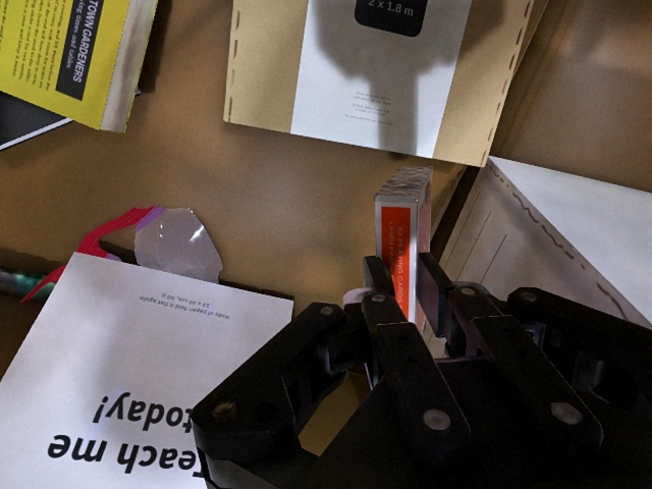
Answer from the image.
The straight-line distance between the surface at (322,155) and the surface at (55,141) is 9.7 inches.
The straight-line distance between the surface at (462,386) and the surface at (376,345) is 1.0 inches.
The straight-line distance between the surface at (202,485) and the surface at (136,417) is 3.1 inches.
Of the surface at (434,308) and the surface at (322,155), the more distant from the viewpoint is the surface at (322,155).
The surface at (202,485) has a depth from the camera of 11.9 inches.
The distance between the lens and the surface at (136,417) is 12.3 inches.
In camera coordinates, the surface at (376,345) has a depth of 4.1 inches.
